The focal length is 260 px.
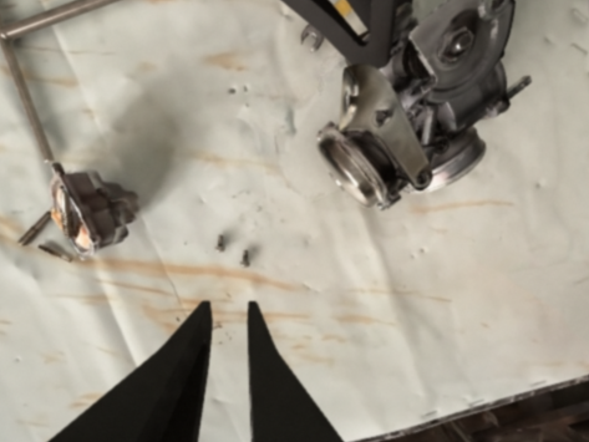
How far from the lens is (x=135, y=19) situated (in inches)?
7.96

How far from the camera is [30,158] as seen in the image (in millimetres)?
192

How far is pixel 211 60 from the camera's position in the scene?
211 millimetres

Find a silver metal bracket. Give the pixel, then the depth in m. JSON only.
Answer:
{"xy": [366, 79], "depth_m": 0.134}

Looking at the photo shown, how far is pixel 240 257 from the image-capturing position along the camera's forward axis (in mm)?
220

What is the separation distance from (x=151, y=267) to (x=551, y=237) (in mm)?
341

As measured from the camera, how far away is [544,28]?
246 mm

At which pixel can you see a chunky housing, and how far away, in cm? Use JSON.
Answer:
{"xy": [90, 217], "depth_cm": 16.1}

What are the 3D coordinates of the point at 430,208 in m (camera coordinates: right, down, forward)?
(0.108, -0.006, 0.241)

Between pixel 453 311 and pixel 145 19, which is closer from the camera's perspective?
pixel 145 19

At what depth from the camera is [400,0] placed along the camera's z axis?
0.17 m

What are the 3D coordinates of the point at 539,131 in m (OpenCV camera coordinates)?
(0.188, -0.066, 0.250)

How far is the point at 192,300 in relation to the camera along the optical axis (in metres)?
0.22

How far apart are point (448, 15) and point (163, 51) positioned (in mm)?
189

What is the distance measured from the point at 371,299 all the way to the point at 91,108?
0.28 metres

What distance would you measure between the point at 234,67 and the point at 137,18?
0.08m

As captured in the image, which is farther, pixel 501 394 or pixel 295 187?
pixel 501 394

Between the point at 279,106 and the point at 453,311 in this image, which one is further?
the point at 453,311

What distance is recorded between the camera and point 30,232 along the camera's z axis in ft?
0.62
